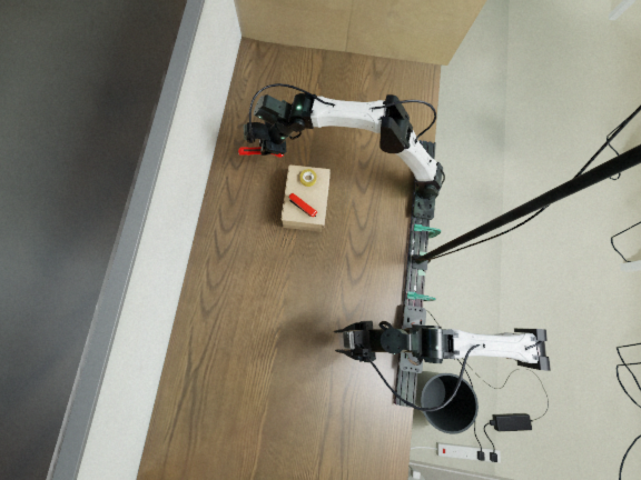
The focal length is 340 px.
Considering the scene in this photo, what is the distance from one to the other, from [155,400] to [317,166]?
96.0 cm

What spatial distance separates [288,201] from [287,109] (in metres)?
0.30

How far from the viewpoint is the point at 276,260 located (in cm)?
117.6

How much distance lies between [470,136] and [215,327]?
1.88 m

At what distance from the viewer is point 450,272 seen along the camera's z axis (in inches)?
77.55

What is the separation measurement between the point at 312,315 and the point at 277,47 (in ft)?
3.48

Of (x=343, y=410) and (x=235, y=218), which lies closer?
(x=343, y=410)

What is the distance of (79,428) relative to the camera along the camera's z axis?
0.69m

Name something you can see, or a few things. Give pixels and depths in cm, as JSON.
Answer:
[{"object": "cardboard box", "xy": [308, 195], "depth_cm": 113.0}]

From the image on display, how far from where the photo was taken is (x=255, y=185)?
4.047 ft

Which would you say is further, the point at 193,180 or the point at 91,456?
the point at 193,180

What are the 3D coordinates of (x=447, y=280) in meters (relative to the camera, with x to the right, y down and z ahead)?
(0.694, 0.223, 1.959)

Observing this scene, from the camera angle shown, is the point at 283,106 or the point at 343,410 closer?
the point at 283,106

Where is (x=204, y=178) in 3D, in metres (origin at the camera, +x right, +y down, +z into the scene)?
(-0.416, -0.220, 1.191)

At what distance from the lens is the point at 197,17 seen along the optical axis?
3.037 ft

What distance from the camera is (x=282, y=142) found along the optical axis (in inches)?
40.80

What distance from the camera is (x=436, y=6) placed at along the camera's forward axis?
1.15m

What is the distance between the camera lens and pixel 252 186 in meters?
1.23
